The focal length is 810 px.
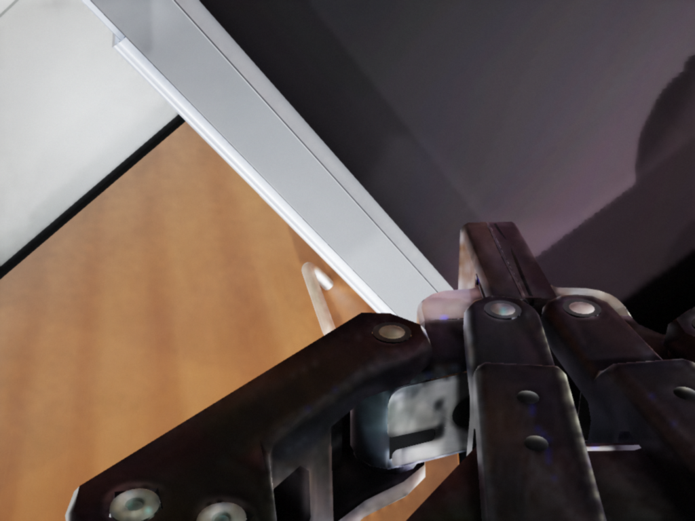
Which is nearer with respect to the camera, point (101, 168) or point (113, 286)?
point (113, 286)

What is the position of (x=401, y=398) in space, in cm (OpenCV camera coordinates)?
(0.8, 2.0, 11.8)

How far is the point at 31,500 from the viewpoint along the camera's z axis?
67.3cm

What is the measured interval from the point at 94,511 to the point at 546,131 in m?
0.310

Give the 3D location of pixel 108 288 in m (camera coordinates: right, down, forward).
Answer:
(-0.252, 0.030, 0.851)

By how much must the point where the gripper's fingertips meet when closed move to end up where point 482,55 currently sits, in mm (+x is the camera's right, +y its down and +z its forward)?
(26, -86, 162)

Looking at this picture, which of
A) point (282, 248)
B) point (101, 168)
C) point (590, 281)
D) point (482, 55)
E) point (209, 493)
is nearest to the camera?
point (209, 493)

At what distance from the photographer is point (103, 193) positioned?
1.058m

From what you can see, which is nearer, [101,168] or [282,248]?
[282,248]

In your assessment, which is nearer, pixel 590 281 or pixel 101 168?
pixel 590 281

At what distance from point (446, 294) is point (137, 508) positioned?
72 millimetres

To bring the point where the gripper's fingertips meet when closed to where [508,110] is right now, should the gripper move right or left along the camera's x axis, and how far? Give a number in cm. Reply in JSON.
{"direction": "right", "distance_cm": 4.1}

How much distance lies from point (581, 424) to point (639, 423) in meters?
0.032

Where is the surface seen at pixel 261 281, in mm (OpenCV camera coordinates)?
(-71, 18, 668)

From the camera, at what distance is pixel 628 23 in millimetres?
342

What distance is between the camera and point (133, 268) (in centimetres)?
84.4

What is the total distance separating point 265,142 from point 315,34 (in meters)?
0.062

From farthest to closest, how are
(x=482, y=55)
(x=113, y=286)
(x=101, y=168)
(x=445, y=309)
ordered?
(x=101, y=168)
(x=113, y=286)
(x=482, y=55)
(x=445, y=309)

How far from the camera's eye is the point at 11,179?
1133 mm

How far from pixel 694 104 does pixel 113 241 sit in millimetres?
705

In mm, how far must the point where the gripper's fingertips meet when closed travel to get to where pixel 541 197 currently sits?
218

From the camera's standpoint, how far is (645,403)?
0.317ft

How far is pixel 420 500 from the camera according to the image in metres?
0.426

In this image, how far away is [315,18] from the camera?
1.019 feet

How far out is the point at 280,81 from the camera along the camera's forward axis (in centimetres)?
32.0

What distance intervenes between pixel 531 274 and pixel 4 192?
1.128m

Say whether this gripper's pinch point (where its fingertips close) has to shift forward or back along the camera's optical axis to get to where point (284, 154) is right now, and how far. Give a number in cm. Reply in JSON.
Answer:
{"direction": "forward", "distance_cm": 10.9}
